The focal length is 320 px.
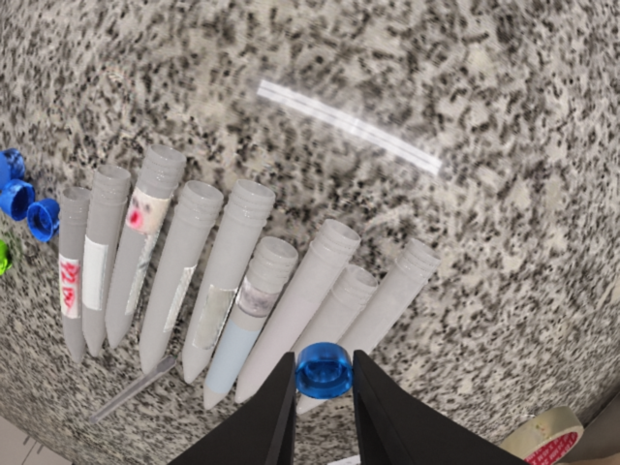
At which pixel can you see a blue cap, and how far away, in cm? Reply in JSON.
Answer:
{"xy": [321, 379], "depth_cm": 10.8}

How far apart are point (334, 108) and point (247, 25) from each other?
0.159 feet

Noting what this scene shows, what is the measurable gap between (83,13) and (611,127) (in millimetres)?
273

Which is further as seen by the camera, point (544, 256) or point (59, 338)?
point (59, 338)

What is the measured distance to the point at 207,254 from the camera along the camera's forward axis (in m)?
0.14

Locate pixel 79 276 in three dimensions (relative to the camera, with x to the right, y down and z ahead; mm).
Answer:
(-115, 22, 131)

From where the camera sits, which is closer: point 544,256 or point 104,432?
point 544,256

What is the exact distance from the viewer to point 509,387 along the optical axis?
17.7cm

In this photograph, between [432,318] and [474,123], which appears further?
[432,318]

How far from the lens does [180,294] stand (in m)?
0.13

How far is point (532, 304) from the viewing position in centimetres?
15.1

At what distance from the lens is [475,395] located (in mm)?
177

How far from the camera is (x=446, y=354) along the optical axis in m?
0.16

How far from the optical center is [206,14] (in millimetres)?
102

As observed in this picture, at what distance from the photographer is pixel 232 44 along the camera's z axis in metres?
0.11

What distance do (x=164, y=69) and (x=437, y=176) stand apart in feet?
0.40

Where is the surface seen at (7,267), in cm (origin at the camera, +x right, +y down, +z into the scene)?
(-19.2, 2.2, 13.8)

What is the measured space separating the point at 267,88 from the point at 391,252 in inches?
3.40

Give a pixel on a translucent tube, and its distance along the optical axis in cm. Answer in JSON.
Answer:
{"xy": [340, 248], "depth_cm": 11.9}
